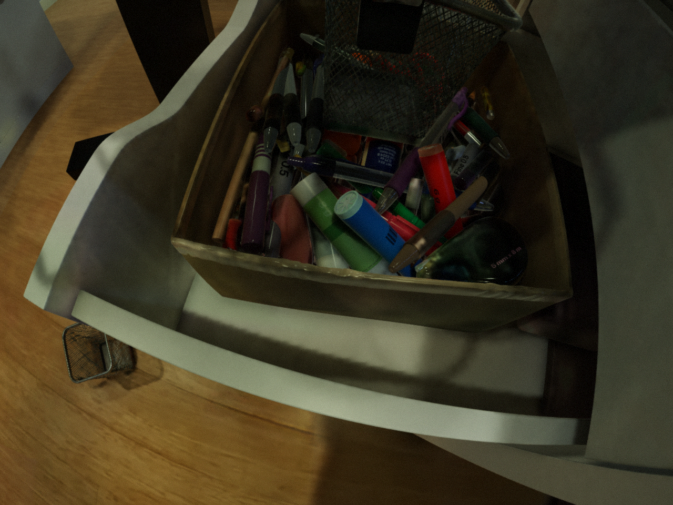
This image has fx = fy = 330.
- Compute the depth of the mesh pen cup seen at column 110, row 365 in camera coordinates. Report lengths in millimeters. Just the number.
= 403
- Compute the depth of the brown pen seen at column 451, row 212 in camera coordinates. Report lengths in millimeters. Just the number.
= 184
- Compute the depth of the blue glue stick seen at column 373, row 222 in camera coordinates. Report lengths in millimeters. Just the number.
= 166
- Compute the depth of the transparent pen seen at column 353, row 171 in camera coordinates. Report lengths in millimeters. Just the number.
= 193
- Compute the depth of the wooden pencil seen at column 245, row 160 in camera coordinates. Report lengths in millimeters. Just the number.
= 195
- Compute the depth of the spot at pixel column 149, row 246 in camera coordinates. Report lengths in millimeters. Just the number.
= 161
